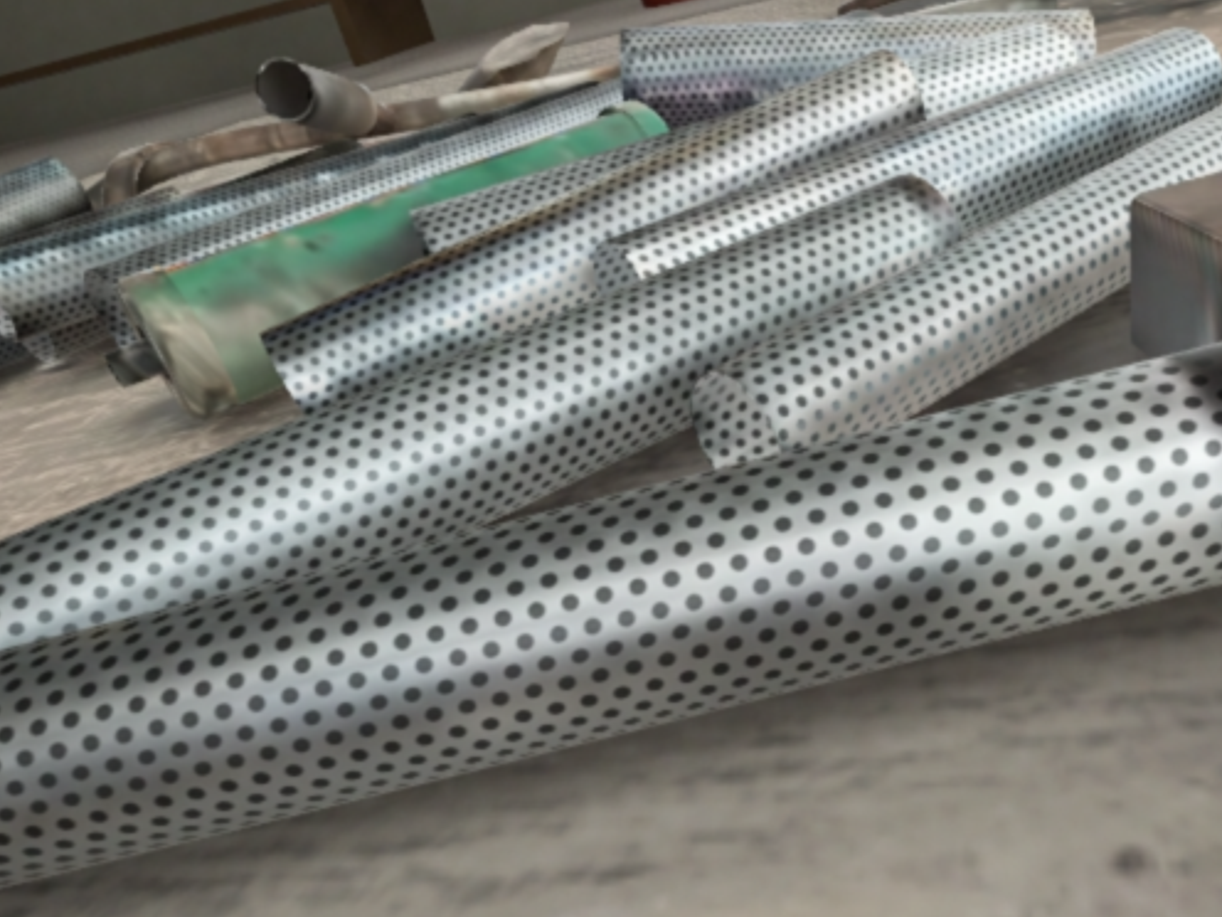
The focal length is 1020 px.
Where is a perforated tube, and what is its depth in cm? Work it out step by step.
Location: (158, 740)
Edges: (524, 518), (580, 744)
Span in the image = √((580 - 524)² + (744 - 518)²) = 233 px
Actual span ≈ 3.9 cm
Distance from the camera = focal length × actual span / span in the image = 1020 × 3.9 / 233 = 17.1 cm
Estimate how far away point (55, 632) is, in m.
0.20
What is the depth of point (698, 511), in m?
0.16
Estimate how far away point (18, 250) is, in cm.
47.1
